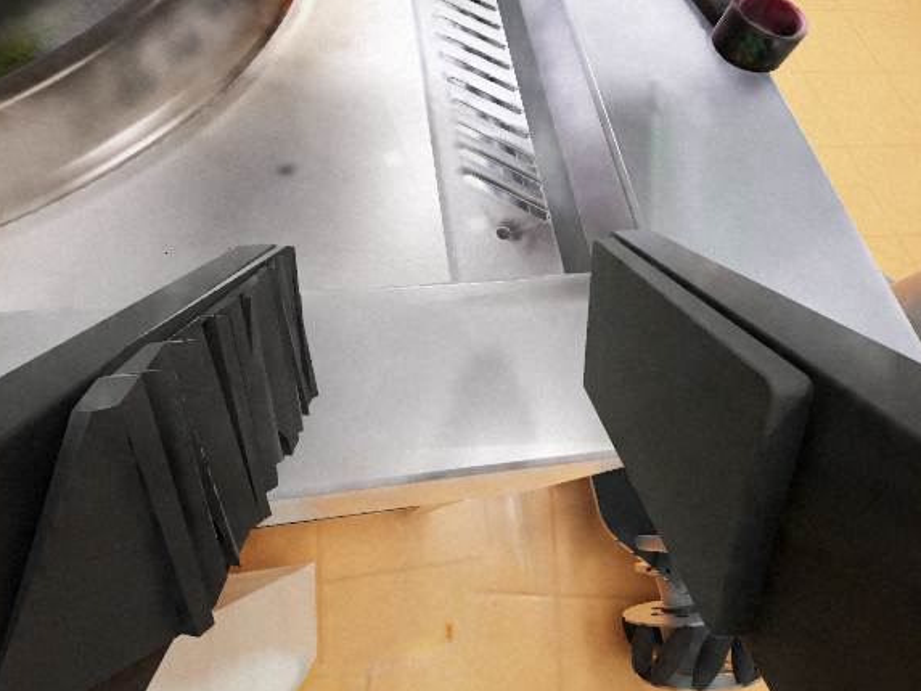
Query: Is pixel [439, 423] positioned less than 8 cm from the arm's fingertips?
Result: Yes
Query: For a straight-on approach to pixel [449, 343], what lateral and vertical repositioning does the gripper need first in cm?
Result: Right: 0.1 cm, down: 2.1 cm
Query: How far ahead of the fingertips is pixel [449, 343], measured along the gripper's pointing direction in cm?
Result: 3.6 cm
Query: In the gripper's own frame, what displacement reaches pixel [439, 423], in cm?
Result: Left: 0.2 cm, down: 3.5 cm, forward: 2.1 cm
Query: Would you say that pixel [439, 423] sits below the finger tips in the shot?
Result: Yes
